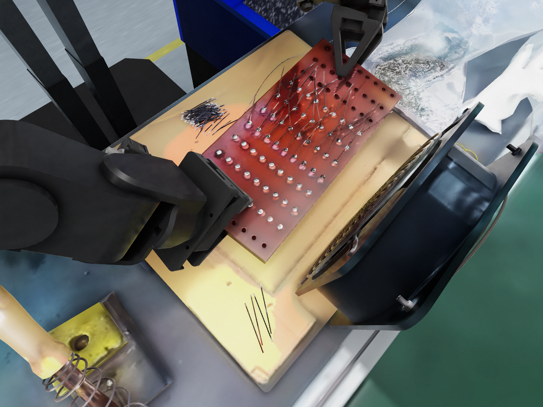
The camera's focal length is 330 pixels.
What depth does the camera see the red perforated board at column 334, row 116 at? Reply in plain English. Around 0.458 m.
For my depth test, please say which of the soldering iron stand at column 139, row 364 and the black fan at column 428, row 231 is the farther object. Reply in plain English. The farther one is the soldering iron stand.
How far away does pixel column 504, row 398 sit from the point where this was shot? Reply in plain English. The depth is 0.400 m.
the depth at pixel column 183, row 146? Reply in plain English. Approximately 0.485 m.
Looking at this photo, what's the depth of pixel column 318, row 393? Reply in plain English. The camera is 0.381 m from pixel column 318, row 393.
